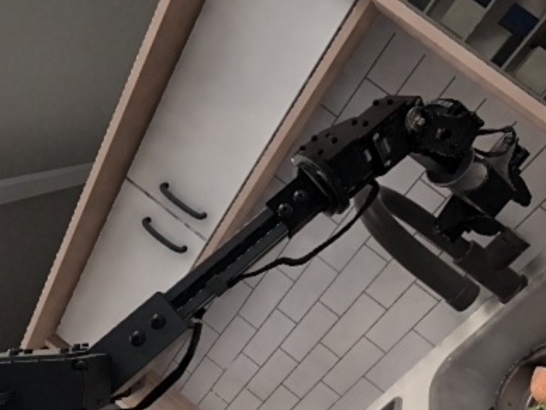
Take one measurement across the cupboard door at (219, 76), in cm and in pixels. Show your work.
Physical span: about 12.8 cm
Endpoints: (181, 53), (286, 118)
Apparent span = sqrt((286 - 181)^2 + (118 - 53)^2) = 123 px
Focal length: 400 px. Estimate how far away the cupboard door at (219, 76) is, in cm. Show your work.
Depth = focal length * physical span / apparent span = 400 * 12.8 / 123 = 41.6 cm
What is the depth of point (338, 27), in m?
0.362
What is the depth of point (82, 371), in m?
0.193
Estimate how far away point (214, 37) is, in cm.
39.7
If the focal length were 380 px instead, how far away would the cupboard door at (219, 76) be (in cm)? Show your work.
Depth = focal length * physical span / apparent span = 380 * 12.8 / 123 = 39.5 cm
